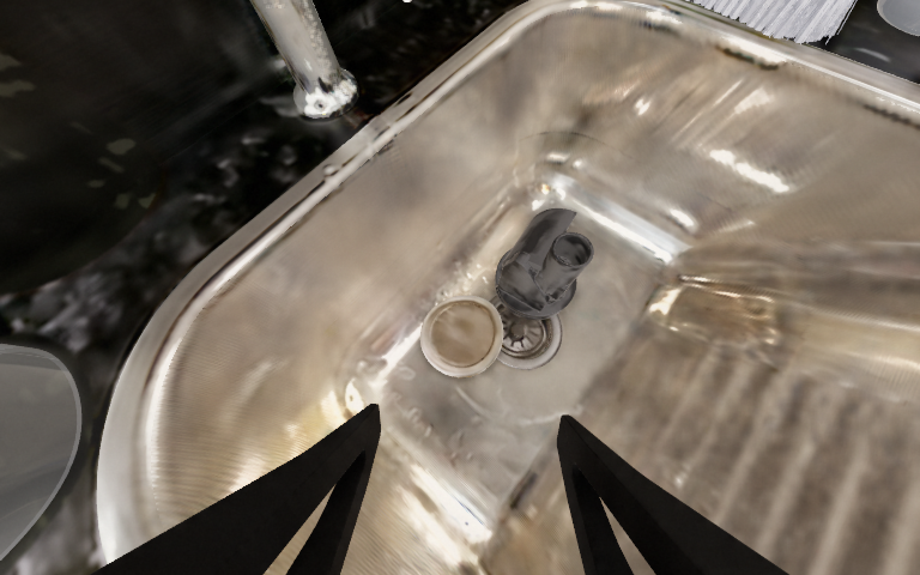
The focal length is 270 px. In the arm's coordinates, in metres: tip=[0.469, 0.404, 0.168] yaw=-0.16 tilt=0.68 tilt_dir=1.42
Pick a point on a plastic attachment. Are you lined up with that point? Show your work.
Plastic attachment: pixel (551, 261)
Spot straight below the gripper: (468, 397)
Gap right in the picture ~ 0.063 m
Gap up in the picture ~ 0.110 m
Picture right, in the arm's axes = (cos(yaw), sin(yaw)) = (cos(-0.16), sin(-0.16)) = (0.987, -0.159)
Picture up, in the arm's axes = (-sin(yaw), cos(yaw)) = (0.159, 0.987)
Move = gap right * picture right + gap up * picture up = 0.063 * (0.987, -0.159) + 0.110 * (0.159, 0.987) = (0.080, 0.099) m
Goal = tip + move = (0.469, 0.404) + (0.080, 0.099) = (0.549, 0.503) m
Length of the move = sqrt(0.080**2 + 0.099**2) = 0.127 m
Lined up (within 0.02 m)? 0.127 >= 0.02, so no
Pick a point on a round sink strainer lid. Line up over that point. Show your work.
Round sink strainer lid: pixel (451, 330)
Spot straight below the gripper: (468, 397)
Gap right in the picture ~ -0.024 m
Gap up in the picture ~ 0.073 m
Picture right, in the arm's axes = (cos(yaw), sin(yaw)) = (cos(-0.16), sin(-0.16)) = (0.987, -0.159)
Picture up, in the arm's axes = (-sin(yaw), cos(yaw)) = (0.159, 0.987)
Move = gap right * picture right + gap up * picture up = -0.024 * (0.987, -0.159) + 0.073 * (0.159, 0.987) = (-0.012, 0.076) m
Goal = tip + move = (0.469, 0.404) + (-0.012, 0.076) = (0.457, 0.480) m
Length of the move = sqrt((-0.012)**2 + 0.076**2) = 0.077 m
Lined up to begin with (within 0.02 m)? 0.077 >= 0.02, so no
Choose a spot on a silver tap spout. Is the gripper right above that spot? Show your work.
Silver tap spout: pixel (300, 30)
Spot straight below the gripper: (468, 397)
Gap right in the picture ~ -0.095 m
Gap up in the picture ~ 0.182 m
Picture right, in the arm's axes = (cos(yaw), sin(yaw)) = (cos(-0.16), sin(-0.16)) = (0.987, -0.159)
Picture up, in the arm's axes = (-sin(yaw), cos(yaw)) = (0.159, 0.987)
Move = gap right * picture right + gap up * picture up = -0.095 * (0.987, -0.159) + 0.182 * (0.159, 0.987) = (-0.065, 0.195) m
Goal = tip + move = (0.469, 0.404) + (-0.065, 0.195) = (0.404, 0.599) m
Length of the move = sqrt((-0.065)**2 + 0.195**2) = 0.206 m
Lined up (within 0.02 m)? 0.206 >= 0.02, so no
